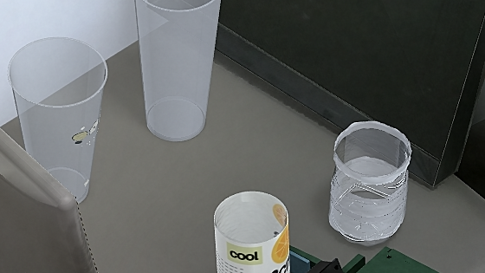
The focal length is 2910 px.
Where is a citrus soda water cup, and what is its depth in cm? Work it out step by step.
Location: (264, 249)
Opposite edges: (216, 255), (289, 253)
Apparent span = sqrt((289 - 216)^2 + (255 - 253)^2) = 73 px
Real span: about 6.0 cm
Depth = focal length * real span / apparent span = 2910 * 6.0 / 73 = 239.2 cm
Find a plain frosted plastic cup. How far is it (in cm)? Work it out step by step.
Location: (175, 45)
Opposite edges: (141, 70), (212, 70)
Apparent span = 212 - 141 = 71 px
Real span: about 6.2 cm
Depth = focal length * real span / apparent span = 2910 * 6.2 / 71 = 254.1 cm
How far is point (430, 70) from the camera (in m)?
2.575
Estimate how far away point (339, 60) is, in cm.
263.2
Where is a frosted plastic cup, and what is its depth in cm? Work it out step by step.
Location: (61, 102)
Opposite edges: (17, 111), (98, 124)
Apparent span = sqrt((98 - 17)^2 + (124 - 111)^2) = 82 px
Real span: about 7.1 cm
Depth = focal length * real span / apparent span = 2910 * 7.1 / 82 = 252.0 cm
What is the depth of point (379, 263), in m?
2.399
